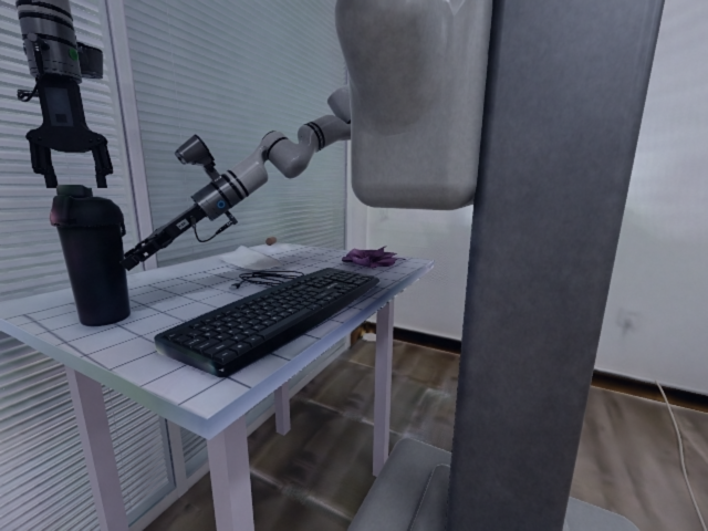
measured depth of the purple cloth seen at 387,261 - 965mm.
far object the coiled black keyboard cable seen at 271,274 vs the black water bottle seen at 92,266 - The coiled black keyboard cable.
farther from lens, the point at 472,308 or the white paper towel seen at 248,256 - The white paper towel seen at 248,256.
greater camera distance (the point at 254,474, the point at 90,273) - The point at 254,474.
